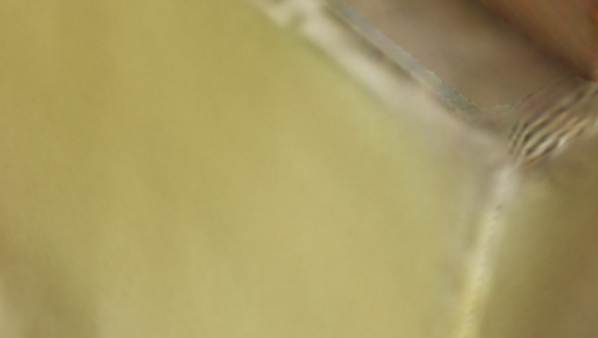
The depth of pixel (142, 197) is 103.5cm.
Measured point to point, pixel (21, 133) and pixel (142, 197) are 6.8cm apart.
The estimated distance from pixel (516, 128) to pixel (154, 39) is 14.3cm.
Looking through the camera, pixel (132, 63) is about 100.4cm away.
The photo places pixel (203, 293) at a depth of 102.9cm.
As for pixel (14, 72) and pixel (516, 128), the farther away is pixel (14, 72).
The straight-line distance between pixel (14, 72) and pixel (203, 293) is 10.3cm.
